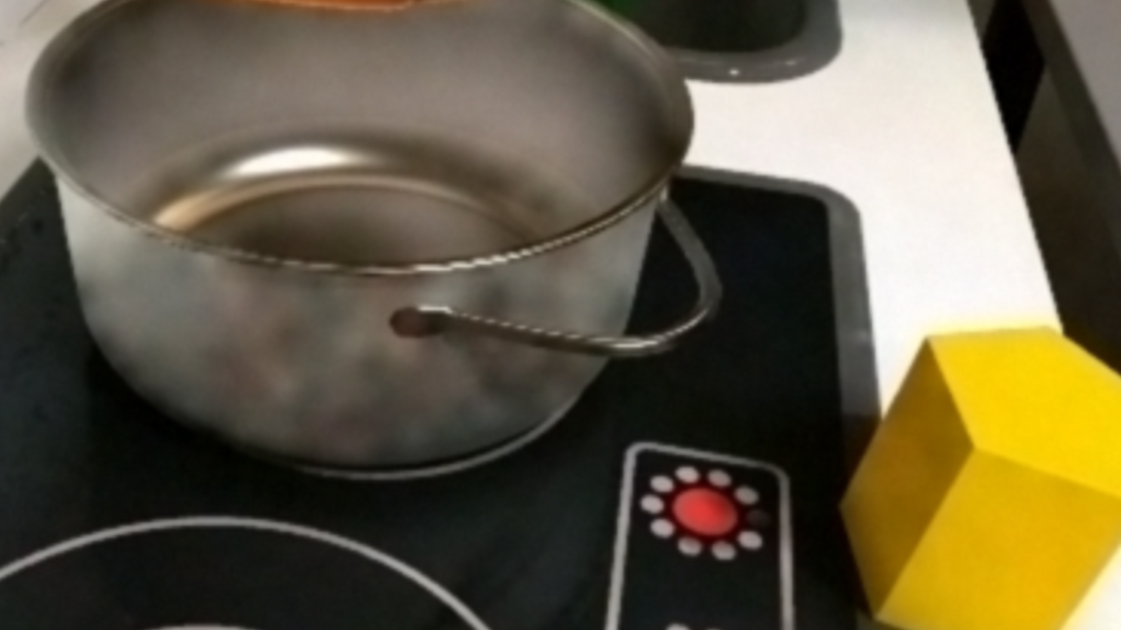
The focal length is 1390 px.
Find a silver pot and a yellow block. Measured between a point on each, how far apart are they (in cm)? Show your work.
Silver pot: at (385, 299), depth ≈ 21.4 cm
Yellow block: at (1045, 447), depth ≈ 20.1 cm
Gap in the image plane ≈ 9.8 cm
Depth gap = 21.4 − 20.1 = 1.3 cm
Straight-line distance = √(gap in the image plane² + depth gap²) = √(9.8² + 1.3²) = 9.9 cm
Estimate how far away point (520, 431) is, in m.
0.25
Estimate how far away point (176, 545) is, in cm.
22.9
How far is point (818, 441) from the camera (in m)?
0.26
